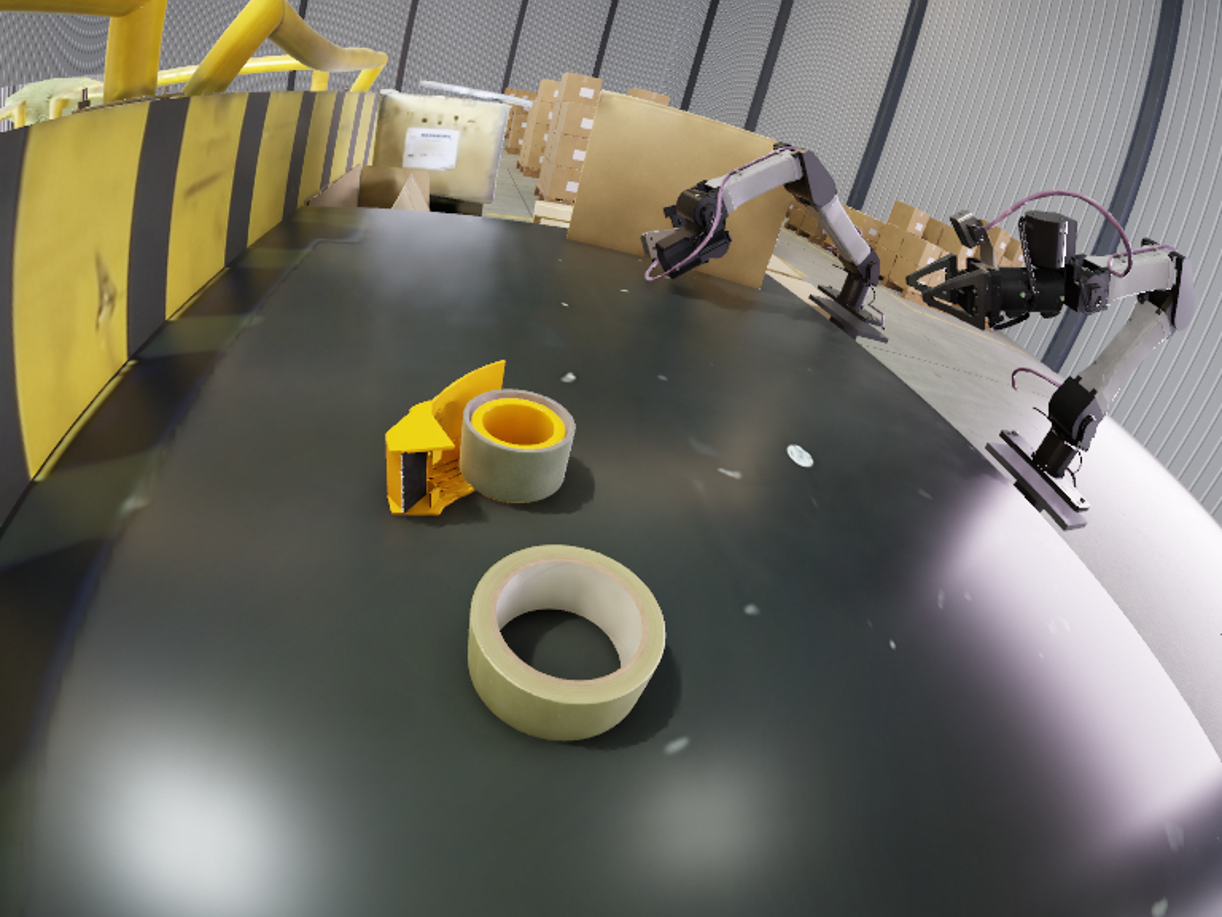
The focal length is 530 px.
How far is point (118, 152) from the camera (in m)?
0.295
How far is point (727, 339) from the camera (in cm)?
78.8
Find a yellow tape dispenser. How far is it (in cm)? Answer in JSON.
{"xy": [425, 476], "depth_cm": 35.7}
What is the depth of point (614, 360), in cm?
62.8
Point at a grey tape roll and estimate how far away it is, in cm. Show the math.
Location: (503, 467)
Endpoints: (461, 441), (569, 451)
Size in the image = √((569 − 461)² + (451 − 441)²) = 108 px
Real size ≈ 7.9 cm
Distance = focal length × real size ÷ size in the image = 530 × 7.9 ÷ 108 = 38.8 cm
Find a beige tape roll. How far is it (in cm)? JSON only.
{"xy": [546, 696], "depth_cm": 22.3}
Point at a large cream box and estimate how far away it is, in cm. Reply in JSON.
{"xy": [422, 142], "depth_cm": 169.7}
